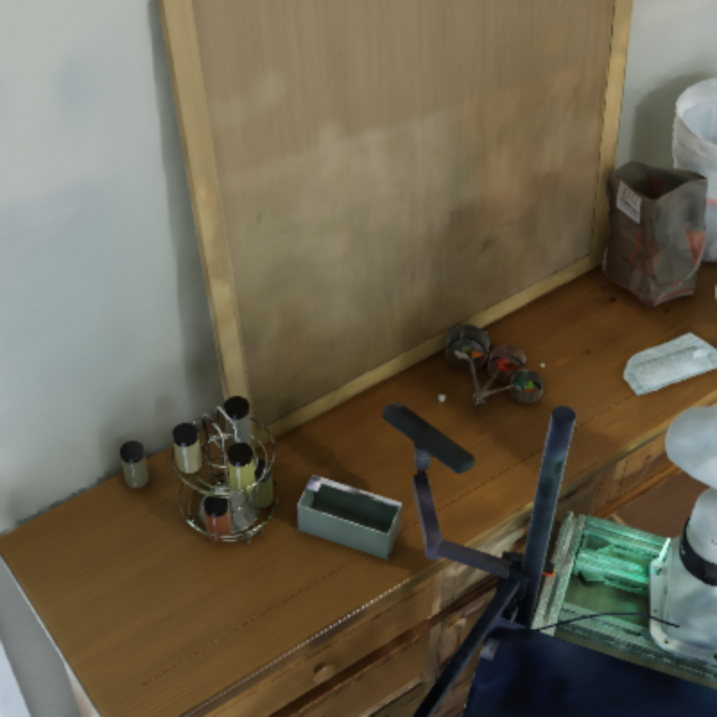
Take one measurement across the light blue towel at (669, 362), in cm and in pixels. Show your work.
True size ≈ 19.0 cm
Edges: (623, 379), (713, 346)
Apparent size = √((713 − 623)² + (379 − 346)²) = 96 px
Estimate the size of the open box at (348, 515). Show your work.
True size ≈ 18.2 cm
Edges: (299, 499), (399, 532)
Apparent size = √((399 − 299)² + (532 − 499)²) = 105 px
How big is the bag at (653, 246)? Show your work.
True size ≈ 27.7 cm
Edges: (651, 306), (657, 166)
Apparent size = √((657 − 651)² + (306 − 166)²) = 140 px
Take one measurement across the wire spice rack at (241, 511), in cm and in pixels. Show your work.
True size ≈ 23.1 cm
Edges: (221, 408), (228, 540)
Apparent size = √((228 − 221)² + (540 − 408)²) = 132 px
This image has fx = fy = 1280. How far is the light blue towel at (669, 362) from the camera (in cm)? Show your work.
Depth = focal length × true size / apparent size = 1280 × 19.0 / 96 = 253.3 cm
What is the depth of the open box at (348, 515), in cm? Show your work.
Depth = focal length × true size / apparent size = 1280 × 18.2 / 105 = 221.9 cm
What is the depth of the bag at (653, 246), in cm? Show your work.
Depth = focal length × true size / apparent size = 1280 × 27.7 / 140 = 253.3 cm
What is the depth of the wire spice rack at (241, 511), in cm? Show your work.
Depth = focal length × true size / apparent size = 1280 × 23.1 / 132 = 224.0 cm
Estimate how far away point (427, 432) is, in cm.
209.3
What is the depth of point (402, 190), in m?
2.236
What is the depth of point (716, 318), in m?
2.553
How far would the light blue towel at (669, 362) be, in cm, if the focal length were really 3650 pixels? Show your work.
Depth = focal length × true size / apparent size = 3650 × 19.0 / 96 = 722.4 cm
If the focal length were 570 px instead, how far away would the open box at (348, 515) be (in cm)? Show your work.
Depth = focal length × true size / apparent size = 570 × 18.2 / 105 = 98.8 cm
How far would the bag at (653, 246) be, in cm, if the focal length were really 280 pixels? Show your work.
Depth = focal length × true size / apparent size = 280 × 27.7 / 140 = 55.4 cm
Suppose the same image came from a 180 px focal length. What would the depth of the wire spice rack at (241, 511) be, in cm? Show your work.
Depth = focal length × true size / apparent size = 180 × 23.1 / 132 = 31.5 cm
